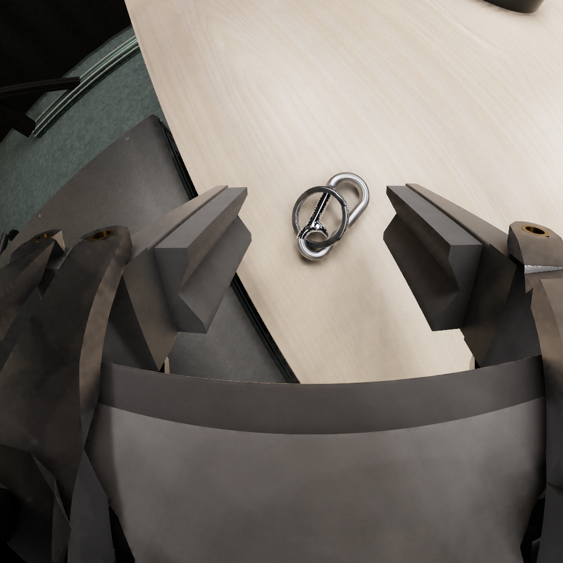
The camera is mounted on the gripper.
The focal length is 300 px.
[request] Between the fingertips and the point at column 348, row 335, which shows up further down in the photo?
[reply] The point at column 348, row 335
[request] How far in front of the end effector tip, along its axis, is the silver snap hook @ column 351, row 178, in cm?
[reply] Around 3.9 cm
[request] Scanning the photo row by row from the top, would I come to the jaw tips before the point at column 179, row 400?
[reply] Yes
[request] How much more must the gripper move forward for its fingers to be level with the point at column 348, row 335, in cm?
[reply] Around 0.6 cm
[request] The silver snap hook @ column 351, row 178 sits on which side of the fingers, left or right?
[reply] Right
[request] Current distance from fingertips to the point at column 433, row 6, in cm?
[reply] Around 22.0 cm
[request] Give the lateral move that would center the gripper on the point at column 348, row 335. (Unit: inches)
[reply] 0.6 in to the right
